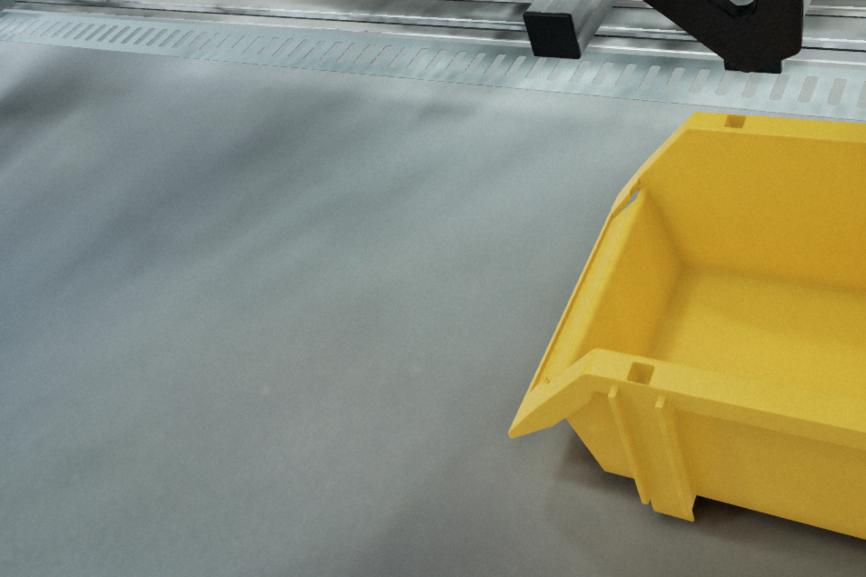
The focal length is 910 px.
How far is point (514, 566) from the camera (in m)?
0.313
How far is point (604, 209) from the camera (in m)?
0.428
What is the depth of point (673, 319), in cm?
36.8
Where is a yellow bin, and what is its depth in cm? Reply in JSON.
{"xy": [841, 366], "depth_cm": 33.2}
